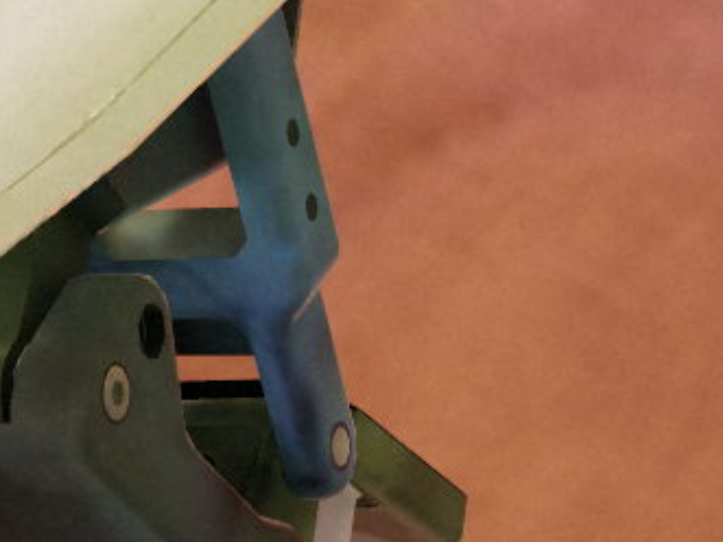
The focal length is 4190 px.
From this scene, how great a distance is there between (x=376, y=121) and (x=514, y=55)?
0.025m

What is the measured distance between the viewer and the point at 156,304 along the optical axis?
16.80 inches

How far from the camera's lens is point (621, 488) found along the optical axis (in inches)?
25.42

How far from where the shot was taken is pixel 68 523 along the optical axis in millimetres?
429

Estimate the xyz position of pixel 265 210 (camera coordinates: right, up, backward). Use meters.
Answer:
(-0.010, 0.006, -0.448)

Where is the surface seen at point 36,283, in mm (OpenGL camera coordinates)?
(-33, -1, -424)

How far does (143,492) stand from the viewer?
423mm

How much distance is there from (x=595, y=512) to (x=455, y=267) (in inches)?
2.09

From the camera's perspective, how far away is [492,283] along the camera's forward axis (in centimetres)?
67.2

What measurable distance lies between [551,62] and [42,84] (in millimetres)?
367

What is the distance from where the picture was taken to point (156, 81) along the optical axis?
328mm

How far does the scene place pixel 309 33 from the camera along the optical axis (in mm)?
698

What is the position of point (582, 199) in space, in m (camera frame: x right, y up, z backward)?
(0.036, 0.011, -0.675)

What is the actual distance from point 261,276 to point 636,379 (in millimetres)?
210

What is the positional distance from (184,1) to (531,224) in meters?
0.354

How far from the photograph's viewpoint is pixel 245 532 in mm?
444

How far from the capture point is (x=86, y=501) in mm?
423
